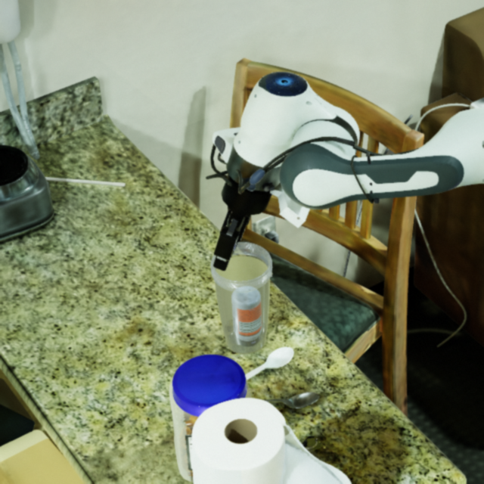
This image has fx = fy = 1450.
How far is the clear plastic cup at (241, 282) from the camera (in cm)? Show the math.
Physical span ≈ 19.8 cm
Opposite edges: (241, 242), (241, 353)
Apparent span = 353 - 242 = 111 px
Distance = focal length × physical span / apparent span = 1450 × 19.8 / 111 = 258.6 cm
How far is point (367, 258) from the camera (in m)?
3.107
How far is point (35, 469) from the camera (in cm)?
246.2
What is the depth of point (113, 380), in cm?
248.2
